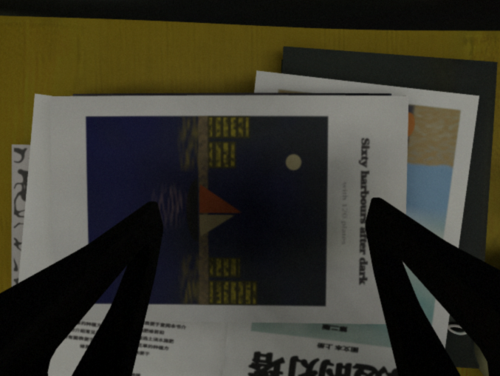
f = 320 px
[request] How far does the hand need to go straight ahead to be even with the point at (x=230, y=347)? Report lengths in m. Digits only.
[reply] 0.034
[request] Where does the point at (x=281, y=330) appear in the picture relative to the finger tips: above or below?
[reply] below
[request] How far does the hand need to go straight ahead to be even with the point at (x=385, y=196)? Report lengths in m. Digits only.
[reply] 0.074
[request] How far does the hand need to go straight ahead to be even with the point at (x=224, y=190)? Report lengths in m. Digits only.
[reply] 0.077
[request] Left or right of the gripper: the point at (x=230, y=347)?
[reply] left
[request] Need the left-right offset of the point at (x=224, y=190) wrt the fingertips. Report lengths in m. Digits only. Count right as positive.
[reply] -0.025
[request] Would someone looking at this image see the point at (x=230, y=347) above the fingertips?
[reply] no
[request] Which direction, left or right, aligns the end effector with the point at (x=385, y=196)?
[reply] right
